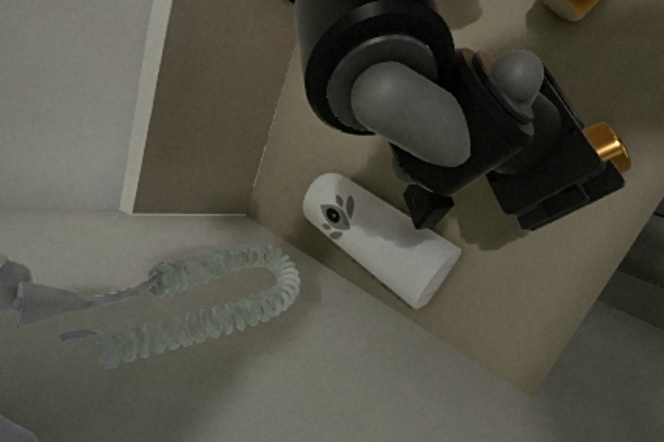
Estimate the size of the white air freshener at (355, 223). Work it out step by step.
Real size ≈ 19.6 cm
Opposite edges: (307, 191), (441, 281)
Size in the image = √((441 - 307)² + (281 - 191)²) = 161 px
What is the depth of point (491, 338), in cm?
37.1
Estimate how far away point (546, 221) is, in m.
0.25
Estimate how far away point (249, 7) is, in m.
0.43
